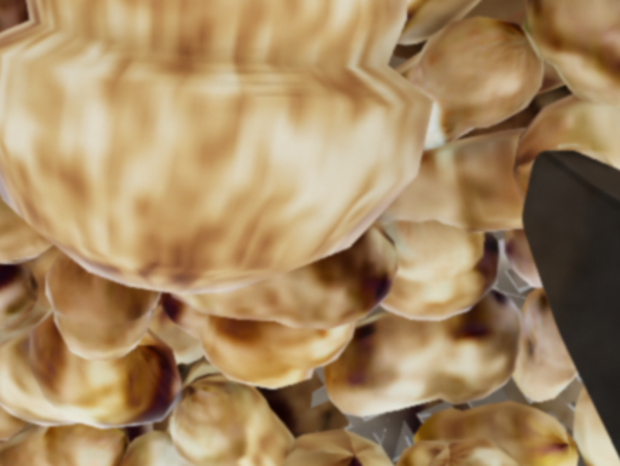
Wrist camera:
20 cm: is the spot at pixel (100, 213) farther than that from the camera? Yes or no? No
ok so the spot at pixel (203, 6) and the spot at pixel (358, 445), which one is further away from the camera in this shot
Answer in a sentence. Checking the spot at pixel (203, 6) against the spot at pixel (358, 445), the farther from the camera turns out to be the spot at pixel (358, 445).
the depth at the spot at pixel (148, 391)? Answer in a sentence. Looking through the camera, the spot at pixel (148, 391) is about 20.6 cm away.
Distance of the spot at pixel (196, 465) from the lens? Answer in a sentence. The picture puts the spot at pixel (196, 465) at a depth of 22.9 cm.
